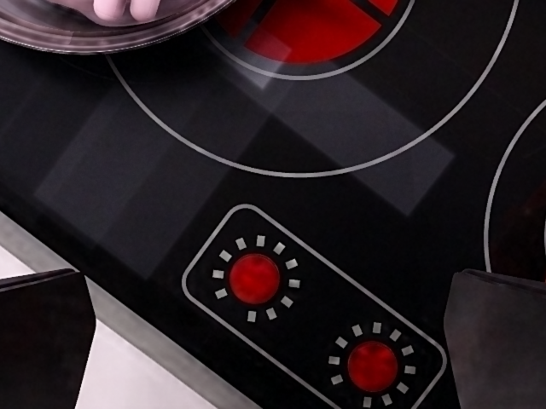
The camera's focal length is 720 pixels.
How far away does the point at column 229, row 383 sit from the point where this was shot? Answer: The point at column 229, row 383 sits about 0.178 m away.
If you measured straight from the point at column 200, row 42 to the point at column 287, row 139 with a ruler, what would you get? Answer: It comes to 0.031 m.
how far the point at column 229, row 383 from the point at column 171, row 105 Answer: roughly 0.070 m
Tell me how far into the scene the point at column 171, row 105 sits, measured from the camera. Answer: 0.174 m from the camera.
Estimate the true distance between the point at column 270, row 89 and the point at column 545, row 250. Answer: 0.077 m
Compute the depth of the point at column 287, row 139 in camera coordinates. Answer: Roughly 0.173 m.
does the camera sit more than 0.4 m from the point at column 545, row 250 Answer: No
